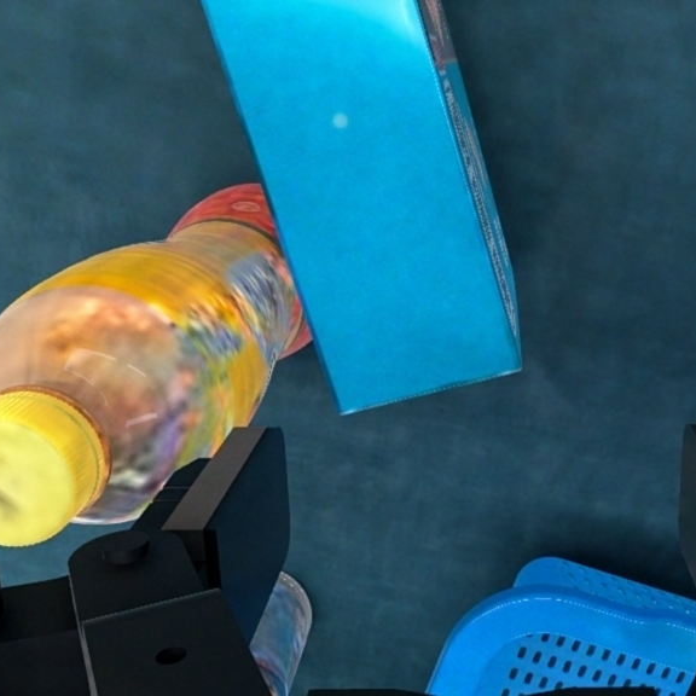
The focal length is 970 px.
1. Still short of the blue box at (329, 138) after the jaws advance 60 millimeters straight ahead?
Yes.
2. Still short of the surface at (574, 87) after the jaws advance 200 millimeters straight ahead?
Yes.
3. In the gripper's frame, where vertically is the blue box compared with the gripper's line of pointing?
Up by 44 millimeters.
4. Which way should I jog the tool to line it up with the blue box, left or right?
Left.
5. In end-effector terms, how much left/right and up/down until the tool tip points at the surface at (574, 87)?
Right by 36 millimeters and up by 53 millimeters.
